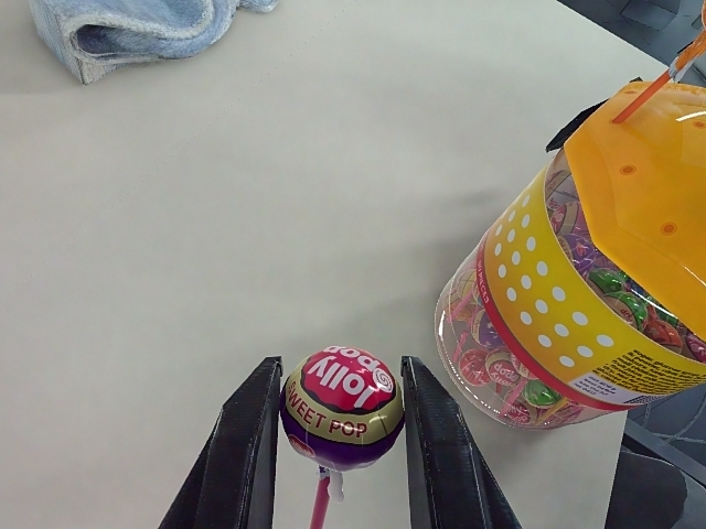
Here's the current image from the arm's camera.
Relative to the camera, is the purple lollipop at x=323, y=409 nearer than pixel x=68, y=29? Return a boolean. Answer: True
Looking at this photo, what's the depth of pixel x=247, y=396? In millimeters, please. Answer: 100 millimeters
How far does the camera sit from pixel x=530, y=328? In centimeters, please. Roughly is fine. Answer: 28 centimeters
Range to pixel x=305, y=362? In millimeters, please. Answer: 108 millimeters
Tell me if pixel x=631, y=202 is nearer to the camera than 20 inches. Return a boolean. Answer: True
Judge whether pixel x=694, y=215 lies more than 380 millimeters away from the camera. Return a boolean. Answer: False
